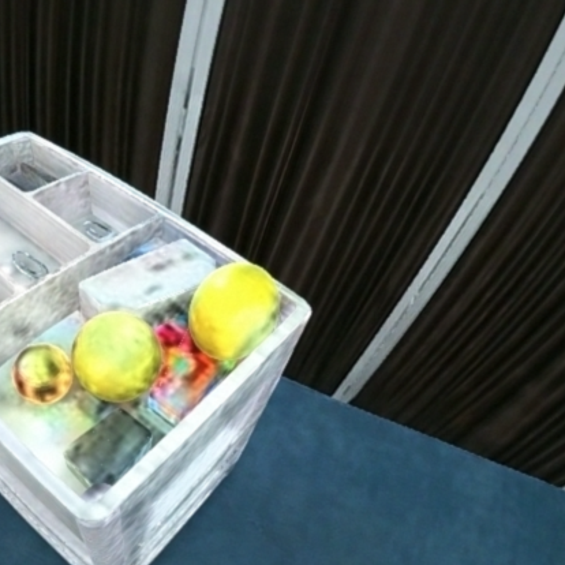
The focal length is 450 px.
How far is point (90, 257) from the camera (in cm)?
18.2
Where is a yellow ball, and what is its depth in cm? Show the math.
Position in the image: (104, 351)
Edge pixels: (84, 324), (148, 388)
Span in pixels = √((148 - 84)² + (388 - 324)²) = 91 px
Actual span ≈ 3.3 cm
Distance = focal length × actual span / span in pixels = 450 × 3.3 / 91 = 16.3 cm
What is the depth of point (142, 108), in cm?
76.1
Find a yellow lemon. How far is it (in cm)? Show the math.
Position in the image: (243, 313)
Edge pixels: (197, 346), (270, 274)
Span in pixels = √((270 - 197)² + (346 - 274)²) = 103 px
Actual span ≈ 4.0 cm
Distance = focal length × actual span / span in pixels = 450 × 4.0 / 103 = 17.5 cm
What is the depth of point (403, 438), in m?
0.45
